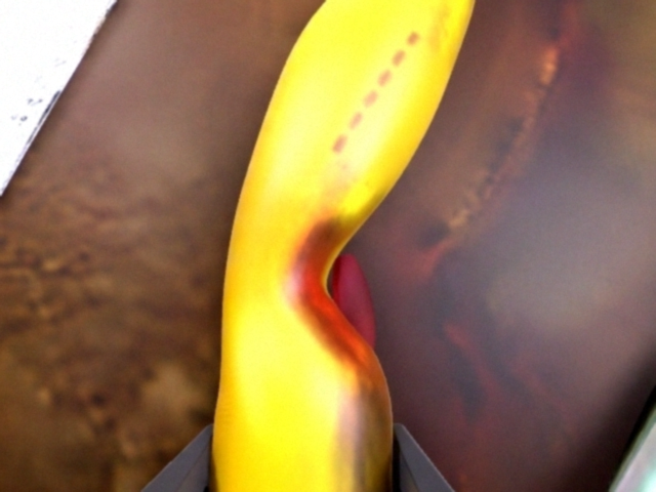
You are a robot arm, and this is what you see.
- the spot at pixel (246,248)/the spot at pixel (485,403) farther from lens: The spot at pixel (485,403).
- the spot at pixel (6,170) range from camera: 150 mm.
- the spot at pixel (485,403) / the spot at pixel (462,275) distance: 42 mm.
